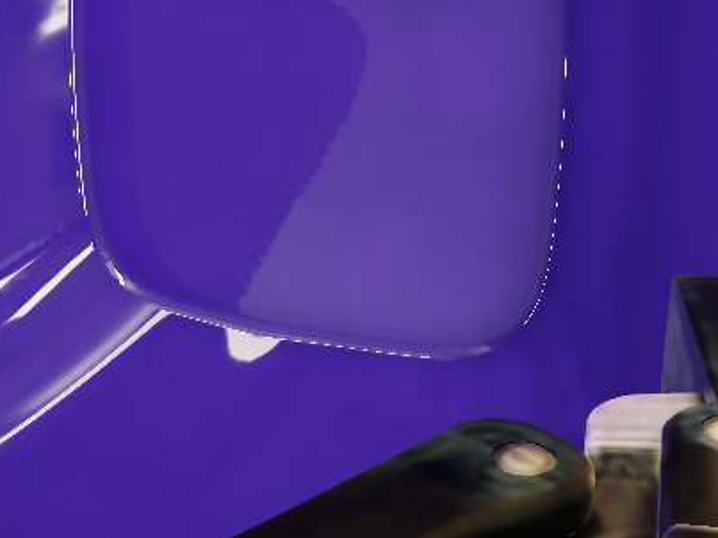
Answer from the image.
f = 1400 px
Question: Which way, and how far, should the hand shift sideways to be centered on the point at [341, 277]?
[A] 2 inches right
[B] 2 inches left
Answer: [B] 2 inches left

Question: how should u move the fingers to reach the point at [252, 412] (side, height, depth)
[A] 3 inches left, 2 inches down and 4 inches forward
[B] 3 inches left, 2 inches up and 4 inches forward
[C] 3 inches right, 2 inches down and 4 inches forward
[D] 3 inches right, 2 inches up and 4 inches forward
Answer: [A] 3 inches left, 2 inches down and 4 inches forward

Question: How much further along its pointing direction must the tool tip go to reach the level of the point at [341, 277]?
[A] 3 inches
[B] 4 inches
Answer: [B] 4 inches

